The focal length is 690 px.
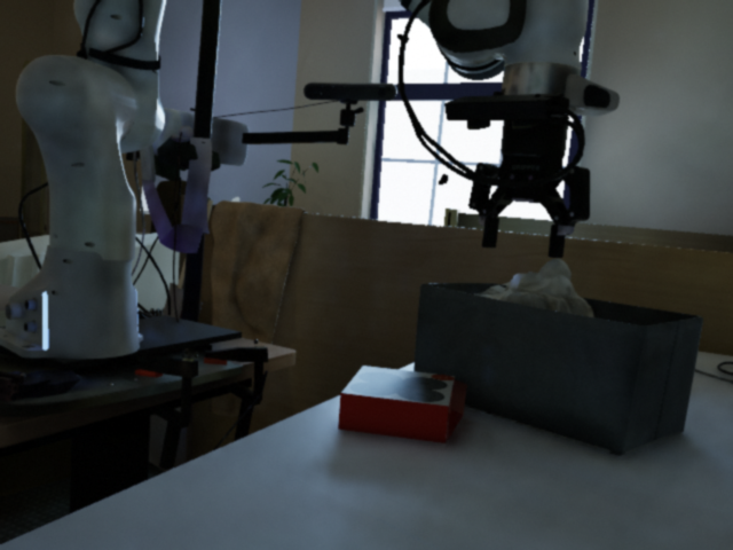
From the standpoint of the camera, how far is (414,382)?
754mm

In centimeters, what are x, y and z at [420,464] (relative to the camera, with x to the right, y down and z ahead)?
(4.9, 17.0, 62.0)

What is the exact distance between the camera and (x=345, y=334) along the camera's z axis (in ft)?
5.615

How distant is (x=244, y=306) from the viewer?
1781 mm

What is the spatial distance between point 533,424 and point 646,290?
766 millimetres

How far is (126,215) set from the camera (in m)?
0.939

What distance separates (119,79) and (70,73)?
9.5cm

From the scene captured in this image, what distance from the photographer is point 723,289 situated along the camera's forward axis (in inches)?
52.42

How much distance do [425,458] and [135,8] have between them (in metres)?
0.667

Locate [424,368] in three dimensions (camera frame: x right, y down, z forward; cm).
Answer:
(7.1, 11.5, 85.4)

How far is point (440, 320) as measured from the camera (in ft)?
2.729

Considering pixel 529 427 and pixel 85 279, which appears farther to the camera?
pixel 85 279

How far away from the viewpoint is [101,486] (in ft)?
3.029

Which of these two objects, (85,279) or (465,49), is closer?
(465,49)

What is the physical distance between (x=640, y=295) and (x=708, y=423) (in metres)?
0.615

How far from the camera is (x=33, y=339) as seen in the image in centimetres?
93.2

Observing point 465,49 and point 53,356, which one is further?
point 53,356
